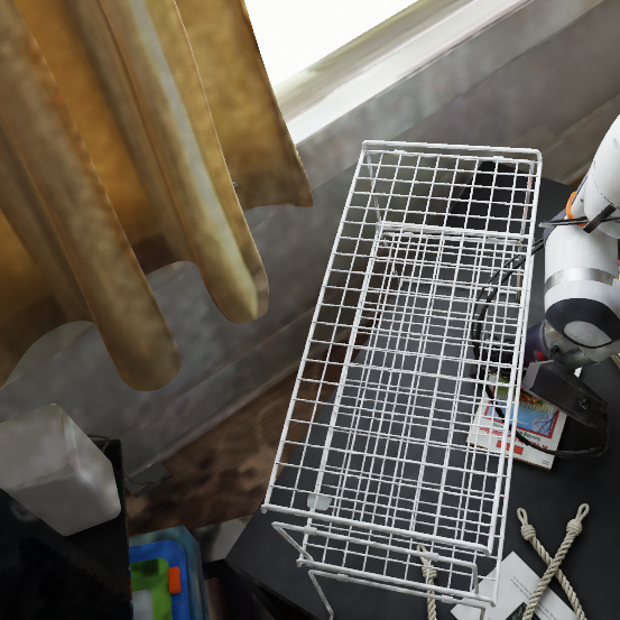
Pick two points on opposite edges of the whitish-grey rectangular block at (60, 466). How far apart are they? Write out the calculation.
Real size ≈ 13.6 cm
Endpoints: (21, 503), (90, 439)
Size in the image = sqrt((90 - 21)^2 + (503 - 439)^2) = 94 px
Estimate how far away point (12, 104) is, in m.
0.725
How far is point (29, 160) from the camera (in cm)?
79.2
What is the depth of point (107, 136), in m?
1.065
